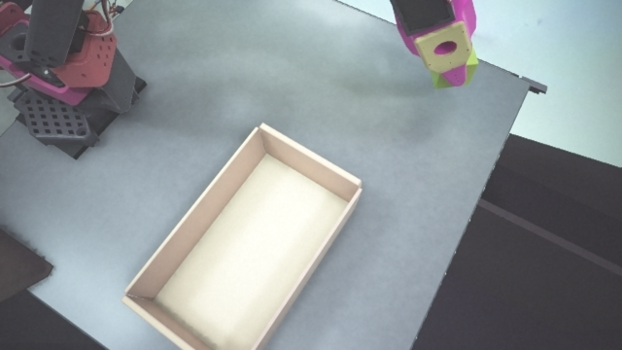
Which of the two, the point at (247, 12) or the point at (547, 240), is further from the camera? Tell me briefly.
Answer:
Probably the point at (547, 240).
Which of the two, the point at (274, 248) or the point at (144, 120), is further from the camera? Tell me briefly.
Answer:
Probably the point at (144, 120).
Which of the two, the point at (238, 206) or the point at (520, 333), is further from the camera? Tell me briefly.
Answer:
Probably the point at (520, 333).
